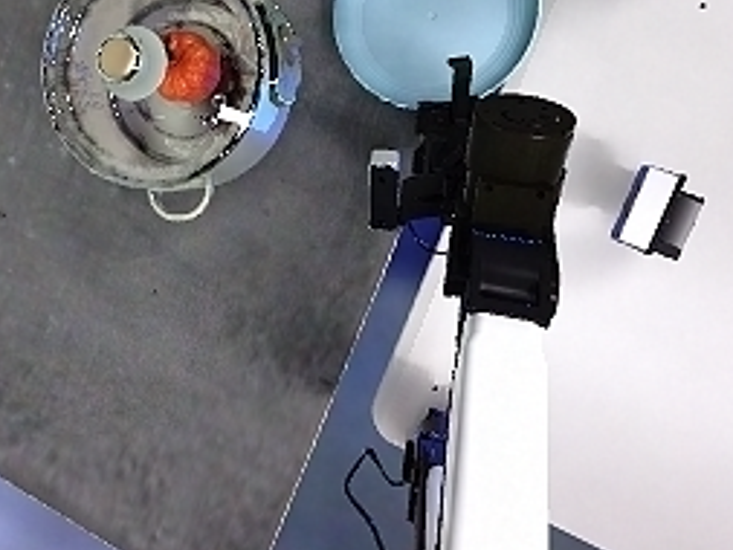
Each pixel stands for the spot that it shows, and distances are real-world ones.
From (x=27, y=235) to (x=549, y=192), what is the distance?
64.8 centimetres

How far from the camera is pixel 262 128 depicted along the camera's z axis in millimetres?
540

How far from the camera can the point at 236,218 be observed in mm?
661

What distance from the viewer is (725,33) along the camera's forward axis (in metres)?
0.577

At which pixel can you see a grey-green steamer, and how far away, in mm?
(285,53), 518 mm

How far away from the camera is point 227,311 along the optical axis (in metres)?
0.686

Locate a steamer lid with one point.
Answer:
(189, 41)

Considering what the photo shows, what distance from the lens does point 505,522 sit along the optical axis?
0.985ft

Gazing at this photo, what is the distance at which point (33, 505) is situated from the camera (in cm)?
158.9

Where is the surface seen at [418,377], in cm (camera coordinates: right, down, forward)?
(4.5, 10.1, 68.0)

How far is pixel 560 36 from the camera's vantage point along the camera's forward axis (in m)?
0.590

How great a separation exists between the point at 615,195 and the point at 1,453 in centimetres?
82.8

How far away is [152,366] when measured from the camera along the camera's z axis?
0.710m

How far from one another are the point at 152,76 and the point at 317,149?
0.718ft

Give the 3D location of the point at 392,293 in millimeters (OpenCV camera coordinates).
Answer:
(40, 21, 1434)

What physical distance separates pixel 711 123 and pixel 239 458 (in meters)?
0.629
